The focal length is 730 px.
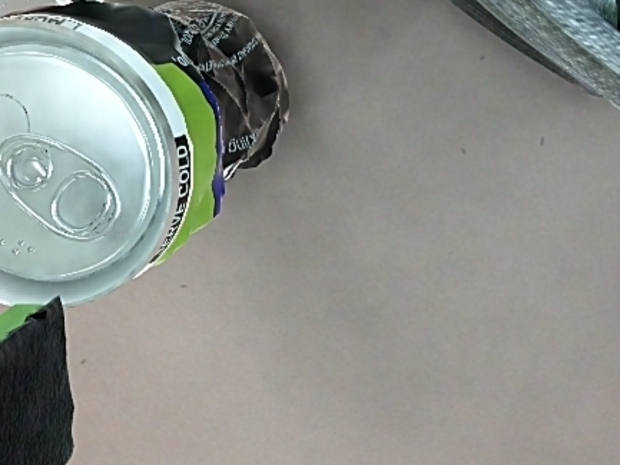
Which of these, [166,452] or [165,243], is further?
[166,452]

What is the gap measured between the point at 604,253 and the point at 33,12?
0.215 m

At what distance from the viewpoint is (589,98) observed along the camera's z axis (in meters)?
0.247

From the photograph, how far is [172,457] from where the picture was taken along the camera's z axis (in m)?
0.327

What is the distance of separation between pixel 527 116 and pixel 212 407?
17.6 centimetres

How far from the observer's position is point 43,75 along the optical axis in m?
0.134

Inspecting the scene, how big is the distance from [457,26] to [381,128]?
4.4 centimetres

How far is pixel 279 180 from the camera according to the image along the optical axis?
27.1 centimetres

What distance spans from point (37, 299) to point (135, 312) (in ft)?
0.517

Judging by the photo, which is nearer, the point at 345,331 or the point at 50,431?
the point at 50,431

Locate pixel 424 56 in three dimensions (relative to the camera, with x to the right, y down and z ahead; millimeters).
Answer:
(40, -61, 247)

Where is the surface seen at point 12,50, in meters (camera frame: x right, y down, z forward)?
(-0.054, -0.033, 0.134)

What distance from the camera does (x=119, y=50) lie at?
0.441 ft

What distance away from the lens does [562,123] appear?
252mm

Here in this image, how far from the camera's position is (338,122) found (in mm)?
260

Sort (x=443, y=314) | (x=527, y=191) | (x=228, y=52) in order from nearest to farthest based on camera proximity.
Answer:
(x=228, y=52)
(x=527, y=191)
(x=443, y=314)

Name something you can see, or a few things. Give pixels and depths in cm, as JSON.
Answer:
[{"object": "black crushed can", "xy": [100, 135], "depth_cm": 13.7}]

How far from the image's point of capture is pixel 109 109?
0.445 feet
